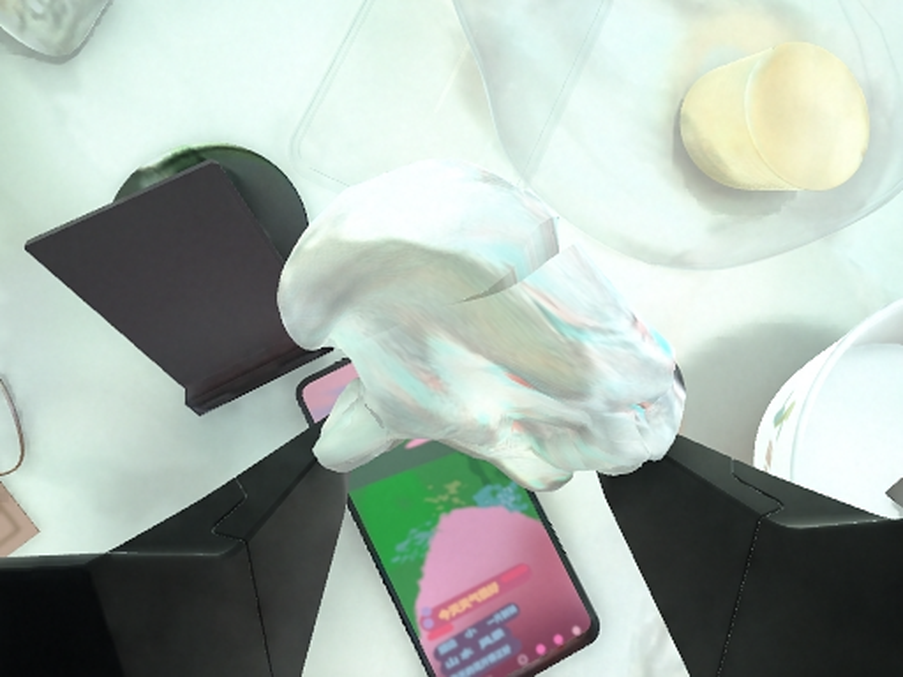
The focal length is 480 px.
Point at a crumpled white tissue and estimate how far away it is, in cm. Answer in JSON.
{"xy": [519, 318], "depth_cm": 8.8}
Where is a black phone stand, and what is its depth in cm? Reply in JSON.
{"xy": [221, 335], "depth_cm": 19.2}
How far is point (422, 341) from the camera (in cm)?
9.3
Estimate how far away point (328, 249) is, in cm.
10.1
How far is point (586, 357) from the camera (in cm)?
8.2
